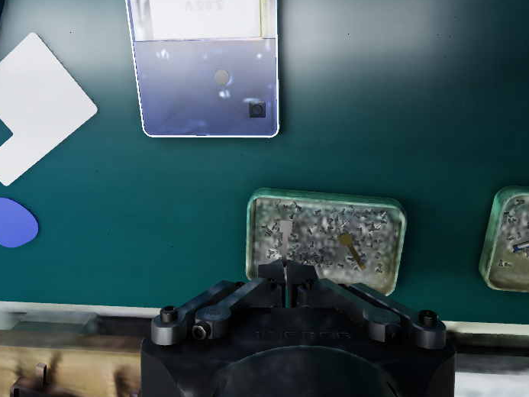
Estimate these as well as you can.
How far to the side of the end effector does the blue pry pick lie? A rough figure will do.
18 centimetres to the left
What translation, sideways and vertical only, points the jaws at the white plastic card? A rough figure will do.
15 centimetres to the left, 9 centimetres up
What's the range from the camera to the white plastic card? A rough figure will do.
23 centimetres
